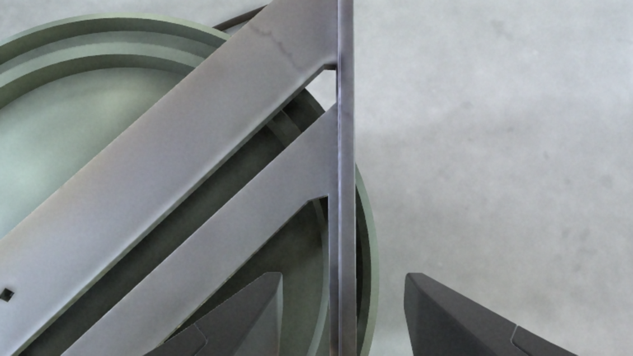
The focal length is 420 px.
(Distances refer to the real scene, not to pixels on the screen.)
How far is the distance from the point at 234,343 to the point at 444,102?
345 mm

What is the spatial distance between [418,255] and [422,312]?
0.27 metres

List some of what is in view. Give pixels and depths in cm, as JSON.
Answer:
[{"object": "metal speed square", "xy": [283, 33], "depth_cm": 12.4}]

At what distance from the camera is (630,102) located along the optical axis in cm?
37.2

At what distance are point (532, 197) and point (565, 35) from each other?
0.15 m

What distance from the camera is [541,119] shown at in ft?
1.22

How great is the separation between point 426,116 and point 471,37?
8.6 cm

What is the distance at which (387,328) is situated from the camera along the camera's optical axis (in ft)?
1.14

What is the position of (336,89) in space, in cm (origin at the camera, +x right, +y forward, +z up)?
(0.6, 12.0, 2.5)

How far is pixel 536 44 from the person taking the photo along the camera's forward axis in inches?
15.00

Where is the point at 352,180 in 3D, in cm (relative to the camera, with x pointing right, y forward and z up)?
(0.9, 10.9, -0.1)

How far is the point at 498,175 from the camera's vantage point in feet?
1.19

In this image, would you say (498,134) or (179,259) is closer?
(179,259)

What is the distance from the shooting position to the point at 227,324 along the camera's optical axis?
2.92 inches

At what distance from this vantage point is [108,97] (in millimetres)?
138

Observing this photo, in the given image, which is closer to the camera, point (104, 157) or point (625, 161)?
point (104, 157)

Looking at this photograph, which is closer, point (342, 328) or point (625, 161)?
point (342, 328)

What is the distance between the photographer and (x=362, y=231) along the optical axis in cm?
12.9
